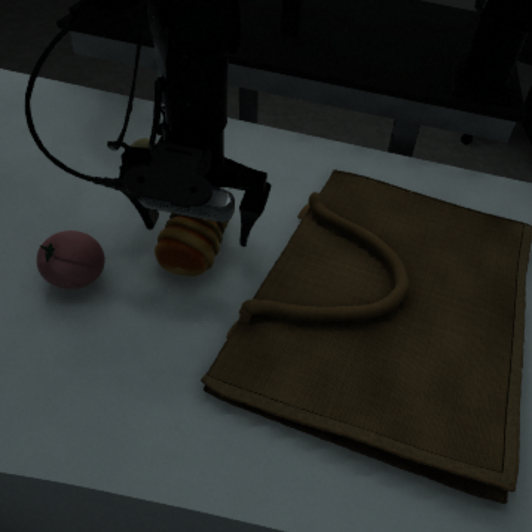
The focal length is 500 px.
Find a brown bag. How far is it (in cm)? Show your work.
Location: (437, 327)
Edges: (267, 273), (522, 368)
Span in the image = √((522 - 267)² + (368 - 273)²) = 272 px
Actual span ≈ 28.3 cm
Depth = focal length · actual span / span in the image = 500 · 28.3 / 272 = 52.0 cm
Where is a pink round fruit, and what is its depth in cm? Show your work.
Location: (78, 269)
Edges: (71, 230), (71, 289)
Span in the image = 289 - 230 = 59 px
Actual span ≈ 5.9 cm
Depth = focal length · actual span / span in the image = 500 · 5.9 / 59 = 50.0 cm
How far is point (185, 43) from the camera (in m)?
0.393
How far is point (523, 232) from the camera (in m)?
0.652
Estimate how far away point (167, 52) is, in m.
0.394
